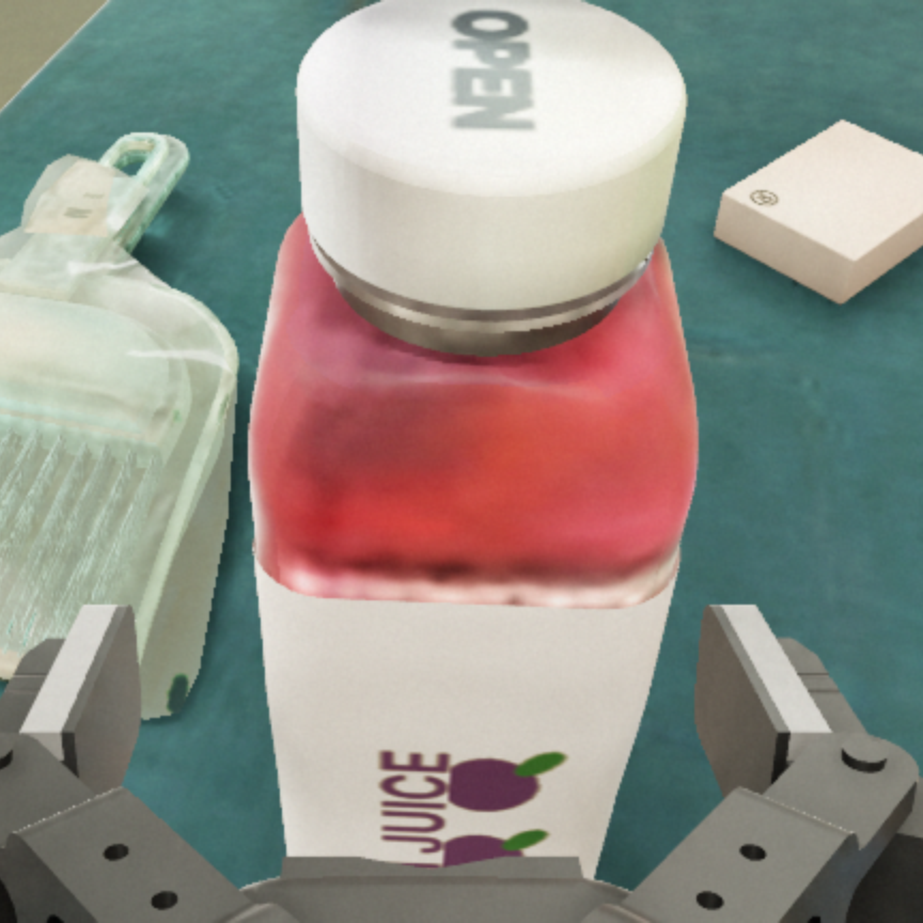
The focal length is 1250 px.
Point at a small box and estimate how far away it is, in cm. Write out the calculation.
Pixel: (885, 201)
Edge pixels: (761, 169), (918, 247)
Size in the image = sqrt((918 - 761)^2 + (247 - 169)^2) = 175 px
Actual size ≈ 6.0 cm
Depth = focal length * actual size / size in the image = 1250 * 6.0 / 175 = 42.9 cm
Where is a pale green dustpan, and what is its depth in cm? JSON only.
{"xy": [45, 377], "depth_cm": 34.3}
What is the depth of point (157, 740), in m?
0.300
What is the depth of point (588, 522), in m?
0.148
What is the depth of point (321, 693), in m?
0.174
